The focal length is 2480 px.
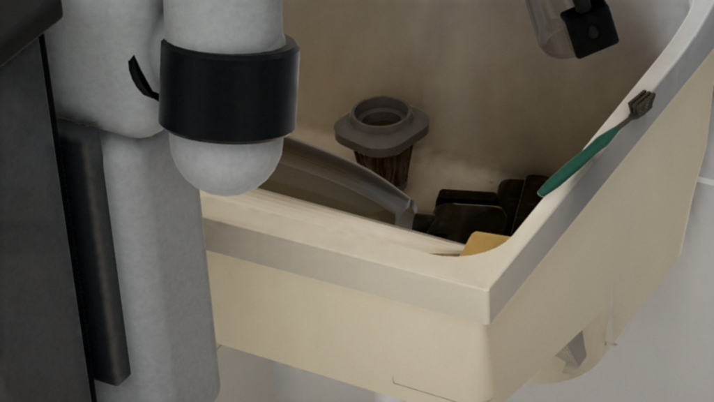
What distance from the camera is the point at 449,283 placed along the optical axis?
1999mm

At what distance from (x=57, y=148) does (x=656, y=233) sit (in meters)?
0.804

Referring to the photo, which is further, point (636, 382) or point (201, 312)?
point (636, 382)

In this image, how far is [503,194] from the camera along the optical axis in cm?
254.6

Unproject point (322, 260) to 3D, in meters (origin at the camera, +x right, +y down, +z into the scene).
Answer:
(-0.029, 0.050, 2.058)

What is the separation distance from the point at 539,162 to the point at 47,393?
895 mm

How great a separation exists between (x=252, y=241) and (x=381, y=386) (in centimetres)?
17.4

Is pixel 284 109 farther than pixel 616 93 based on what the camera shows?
No

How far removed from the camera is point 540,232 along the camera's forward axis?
205.6cm

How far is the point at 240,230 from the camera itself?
2.088 meters

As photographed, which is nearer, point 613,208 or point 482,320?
point 482,320

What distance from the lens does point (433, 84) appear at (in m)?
2.582

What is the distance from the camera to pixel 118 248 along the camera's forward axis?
1.806 meters

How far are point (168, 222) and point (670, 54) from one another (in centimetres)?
64.1

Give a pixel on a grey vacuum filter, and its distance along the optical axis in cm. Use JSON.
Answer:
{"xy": [381, 129], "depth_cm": 251.9}

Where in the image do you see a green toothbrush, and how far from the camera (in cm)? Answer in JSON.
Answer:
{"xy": [635, 105], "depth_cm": 218.3}

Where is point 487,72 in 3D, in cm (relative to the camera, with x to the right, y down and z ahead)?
(13.4, -13.1, 254.0)

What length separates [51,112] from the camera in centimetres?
172.6

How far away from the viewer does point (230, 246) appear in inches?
82.83
